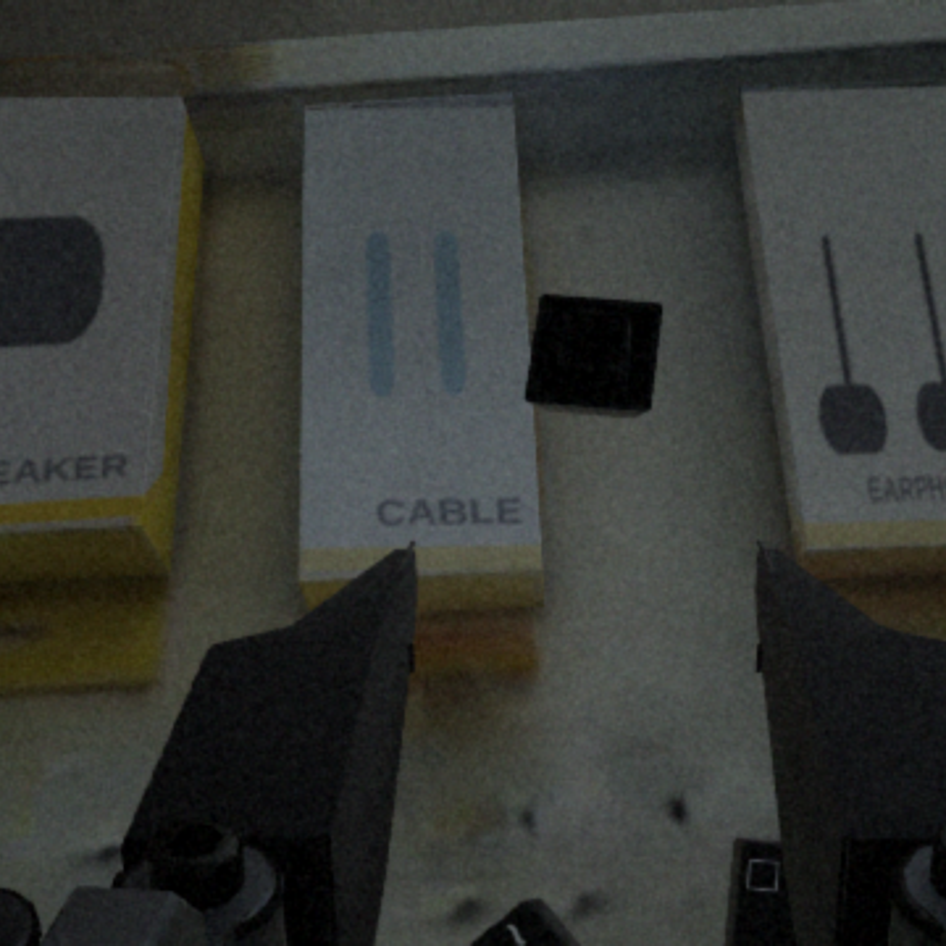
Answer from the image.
1. gripper-frame offset to the spot at pixel 729,897? Use a full sentence.
The fingertips will meet the spot at pixel 729,897 after a gripper-frame move of 19 millimeters to the right, 59 millimeters down and 25 millimeters forward.
2. How far from the camera would you say the spot at pixel 574,321 is? Use a full sentence.
Seen from the camera, the spot at pixel 574,321 lies at a depth of 229 millimeters.
3. Distance from the jaw tips to the small black keycap located at 571,348 along the approach axis? Use a full sentence.
Counting only the direction the gripper points, the small black keycap located at 571,348 is ahead of the jaw tips by 81 millimeters.
4. Could you work out how far sideways the hand has to go to line up with the small black keycap located at 571,348? Use a full sentence.
Lining my fingers up with the small black keycap located at 571,348 takes a sideways move of 1 millimeter to the left.
5. Is my end effector aligned on the spot at pixel 518,944 inside 30 millimeters? Write 1 for yes and 0 for no.
0
6. Along the line the hand is pointing, how far ahead of the fingertips does the spot at pixel 518,944 lie? Use a full sentence.
Along the gripper's pointing direction, the spot at pixel 518,944 lies ahead of the fingertips by 15 millimeters.
